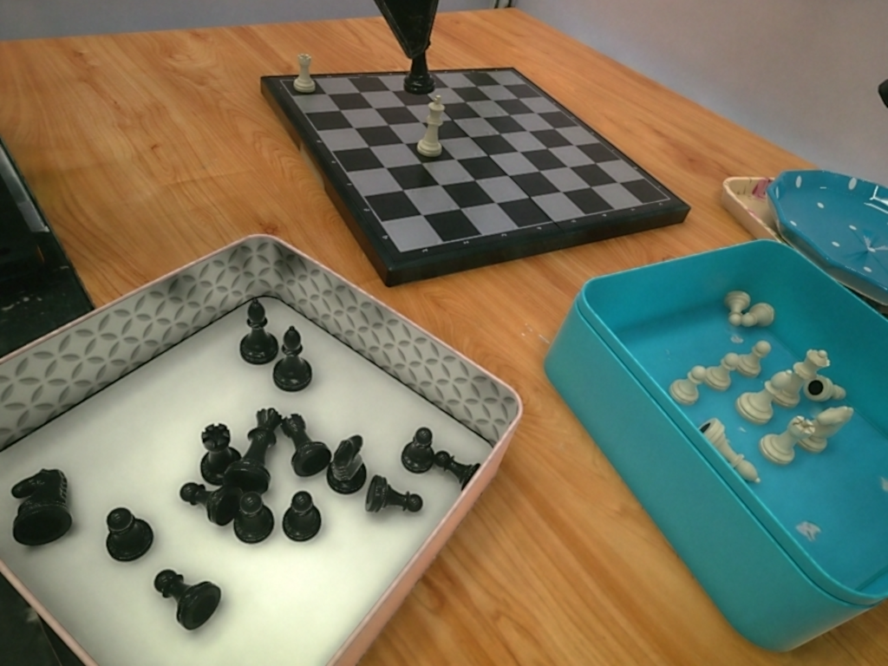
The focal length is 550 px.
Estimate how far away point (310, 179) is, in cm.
42.8
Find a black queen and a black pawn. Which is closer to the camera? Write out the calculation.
Black queen: pixel (244, 469), depth ≈ 22.8 cm
Black pawn: pixel (199, 598), depth ≈ 19.5 cm
Compare the depths: 19.5 < 22.8
Answer: black pawn
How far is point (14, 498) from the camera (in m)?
0.22
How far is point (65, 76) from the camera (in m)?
0.47
